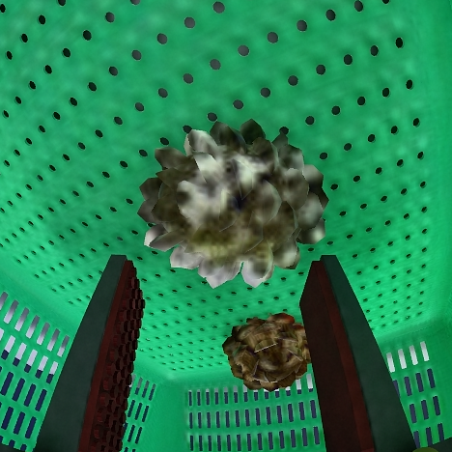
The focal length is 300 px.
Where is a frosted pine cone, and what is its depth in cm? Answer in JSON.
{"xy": [280, 193], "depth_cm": 6.3}
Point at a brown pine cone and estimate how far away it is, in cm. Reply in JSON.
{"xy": [268, 366], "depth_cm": 12.6}
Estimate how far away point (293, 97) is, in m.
0.067
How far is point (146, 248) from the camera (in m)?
0.107
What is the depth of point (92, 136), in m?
0.077
